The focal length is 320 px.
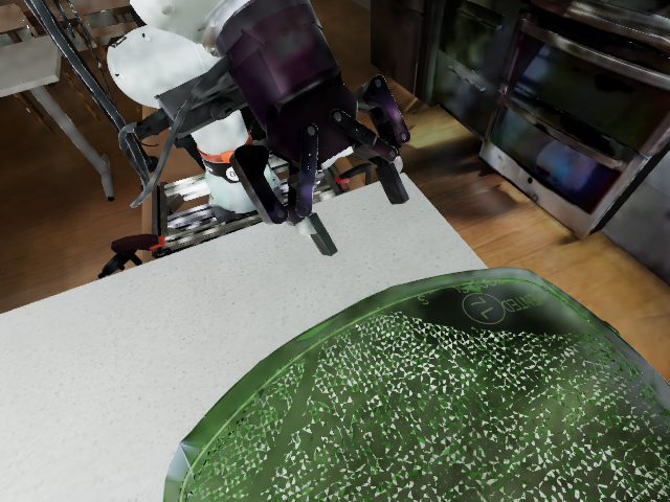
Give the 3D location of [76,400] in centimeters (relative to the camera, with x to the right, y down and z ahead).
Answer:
(-34.1, 19.7, 42.7)

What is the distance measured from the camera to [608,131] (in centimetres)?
122.4

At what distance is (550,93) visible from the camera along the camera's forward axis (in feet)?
4.515

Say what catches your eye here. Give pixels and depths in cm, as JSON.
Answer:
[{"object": "oven door", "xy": [549, 165], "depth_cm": 151.2}]

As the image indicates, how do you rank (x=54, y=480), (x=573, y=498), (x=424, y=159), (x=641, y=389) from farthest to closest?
(x=424, y=159) → (x=54, y=480) → (x=641, y=389) → (x=573, y=498)

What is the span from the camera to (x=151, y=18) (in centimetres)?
16.8

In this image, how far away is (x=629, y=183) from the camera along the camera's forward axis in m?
1.249

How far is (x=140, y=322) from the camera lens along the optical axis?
0.489 metres

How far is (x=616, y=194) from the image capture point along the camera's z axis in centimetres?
128.6

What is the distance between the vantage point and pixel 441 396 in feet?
0.551

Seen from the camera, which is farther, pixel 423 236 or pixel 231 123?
pixel 231 123

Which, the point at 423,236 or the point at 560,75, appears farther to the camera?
the point at 560,75

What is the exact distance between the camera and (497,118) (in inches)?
66.29

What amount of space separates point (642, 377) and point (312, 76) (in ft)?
0.839

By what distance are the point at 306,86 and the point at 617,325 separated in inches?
65.21

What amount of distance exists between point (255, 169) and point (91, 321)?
1.491 feet

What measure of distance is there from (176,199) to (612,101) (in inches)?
60.14

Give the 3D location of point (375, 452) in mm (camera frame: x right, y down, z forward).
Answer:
(19, 97, 155)
